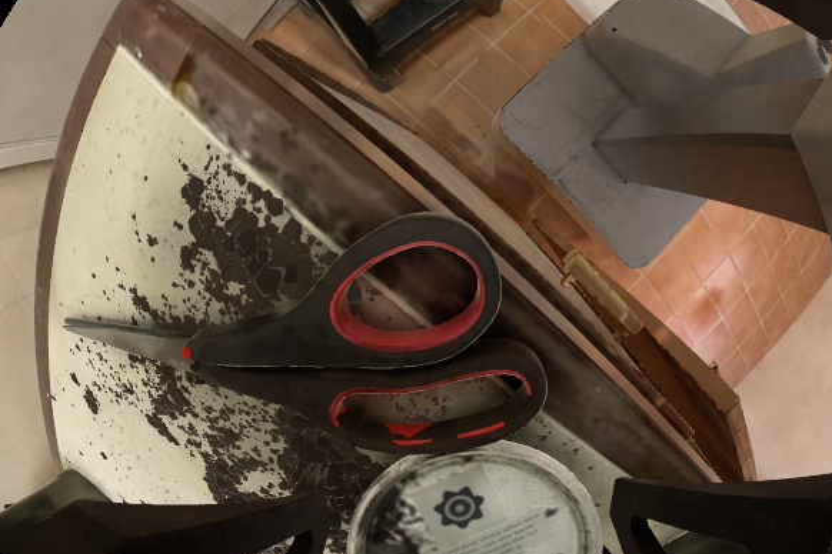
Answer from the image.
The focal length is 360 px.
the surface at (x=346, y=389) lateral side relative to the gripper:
Left
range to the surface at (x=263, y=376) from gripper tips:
0.076 m
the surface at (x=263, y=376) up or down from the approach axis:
Up
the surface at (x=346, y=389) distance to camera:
0.101 m
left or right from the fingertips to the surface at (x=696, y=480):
Right
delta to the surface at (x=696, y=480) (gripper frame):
Right by 0.116 m, down by 0.029 m and forward by 0.043 m
